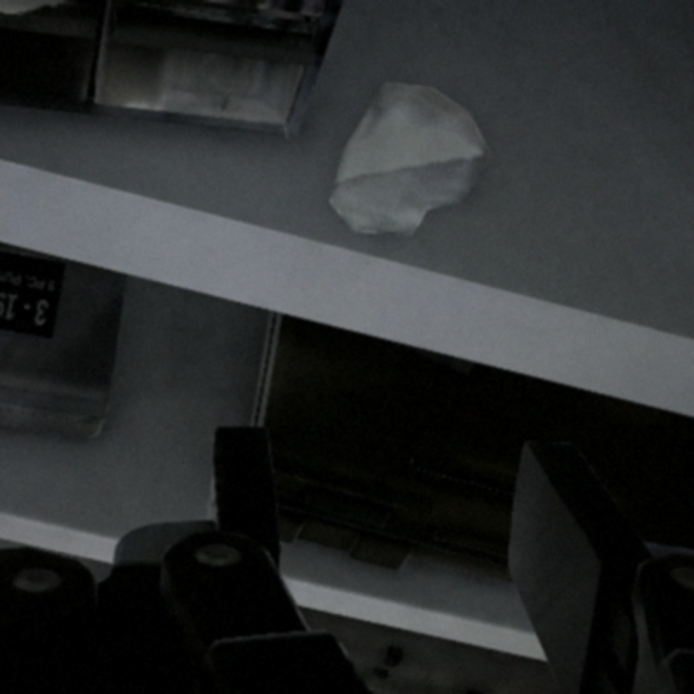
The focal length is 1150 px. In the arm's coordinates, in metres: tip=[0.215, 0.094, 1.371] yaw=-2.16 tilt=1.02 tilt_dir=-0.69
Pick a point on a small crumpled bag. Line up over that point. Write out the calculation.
Small crumpled bag: pixel (422, 151)
Spot straight below the gripper: below the image
Gap right in the image: about 0.068 m
Gap up in the image: about 0.234 m
Image right, in the arm's axes = (cos(yaw), sin(yaw)) = (cos(-2.16), sin(-2.16)) = (-0.556, -0.831)
Image up, in the arm's axes = (-sin(yaw), cos(yaw)) = (0.831, -0.556)
Move = gap right * image right + gap up * image up = 0.068 * (-0.556, -0.831) + 0.234 * (0.831, -0.556) = (0.157, -0.187) m
Goal = tip + move = (0.215, 0.094) + (0.157, -0.187) = (0.372, -0.093) m
Distance to move = sqrt(0.157^2 + (-0.187)^2) = 0.244 m
Already lined up (within 0.02 m)? 0.244 >= 0.02, so no
